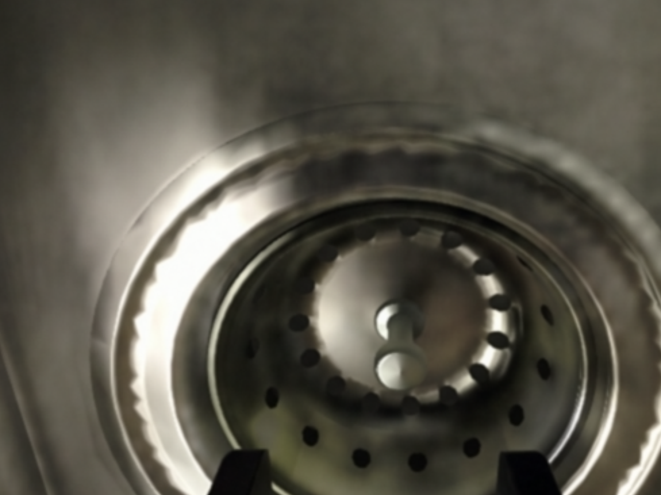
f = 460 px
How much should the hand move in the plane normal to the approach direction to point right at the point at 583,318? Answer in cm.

right by 4.0 cm, up by 2.1 cm

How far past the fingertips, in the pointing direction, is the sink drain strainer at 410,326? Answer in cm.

4.3 cm

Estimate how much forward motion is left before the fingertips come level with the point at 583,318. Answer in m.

0.020 m

